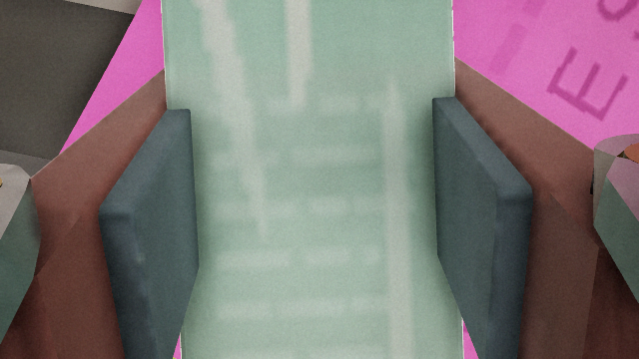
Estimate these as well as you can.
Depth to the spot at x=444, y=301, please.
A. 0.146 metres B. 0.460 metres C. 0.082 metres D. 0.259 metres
C
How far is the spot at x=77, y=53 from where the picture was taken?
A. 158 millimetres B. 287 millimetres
A
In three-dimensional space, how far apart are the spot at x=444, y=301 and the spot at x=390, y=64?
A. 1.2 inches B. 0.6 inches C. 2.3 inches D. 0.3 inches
A
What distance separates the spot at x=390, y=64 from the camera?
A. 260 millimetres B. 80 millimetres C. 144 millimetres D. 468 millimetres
B
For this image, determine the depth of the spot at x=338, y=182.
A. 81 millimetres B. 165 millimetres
A
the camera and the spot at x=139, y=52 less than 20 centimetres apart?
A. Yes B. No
A
